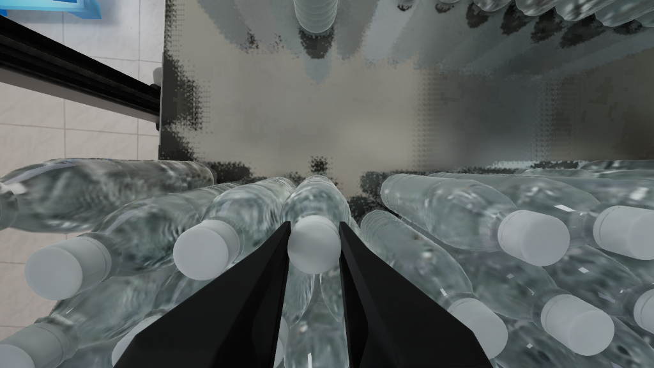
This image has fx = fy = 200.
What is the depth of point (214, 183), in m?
0.307
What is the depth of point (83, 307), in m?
0.129
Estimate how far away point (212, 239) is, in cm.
10.2
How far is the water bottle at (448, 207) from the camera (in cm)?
16.2
